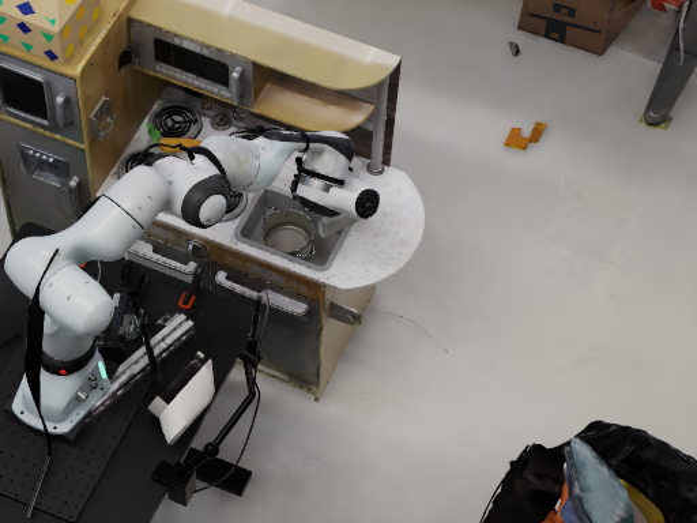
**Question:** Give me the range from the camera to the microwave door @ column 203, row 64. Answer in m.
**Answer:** About 3.95m.

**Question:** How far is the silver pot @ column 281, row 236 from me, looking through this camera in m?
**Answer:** About 4.17m.

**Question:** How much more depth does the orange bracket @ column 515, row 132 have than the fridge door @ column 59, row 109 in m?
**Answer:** About 1.16m.

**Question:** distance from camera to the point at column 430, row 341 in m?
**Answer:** About 4.61m.

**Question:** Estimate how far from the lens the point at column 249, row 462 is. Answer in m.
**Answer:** About 4.38m.

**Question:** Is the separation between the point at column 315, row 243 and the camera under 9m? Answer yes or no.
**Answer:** Yes.

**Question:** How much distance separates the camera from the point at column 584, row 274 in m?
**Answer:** About 4.75m.

